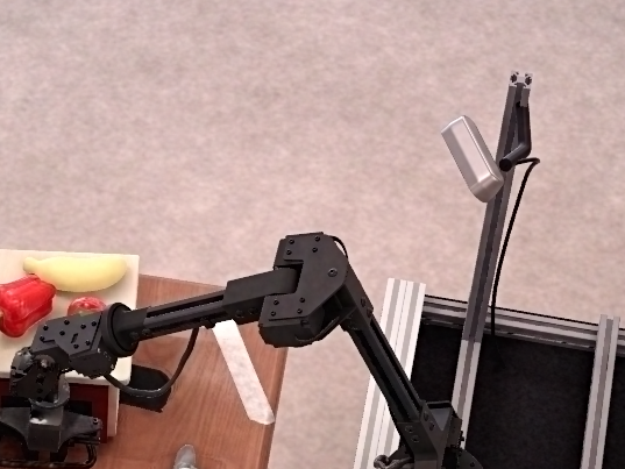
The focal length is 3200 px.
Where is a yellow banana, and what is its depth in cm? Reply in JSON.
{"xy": [94, 271], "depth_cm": 298.1}
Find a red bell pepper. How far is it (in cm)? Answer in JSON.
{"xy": [6, 308], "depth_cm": 293.2}
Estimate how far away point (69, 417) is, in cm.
292.9
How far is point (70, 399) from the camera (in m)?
2.97
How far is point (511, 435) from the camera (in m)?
3.10
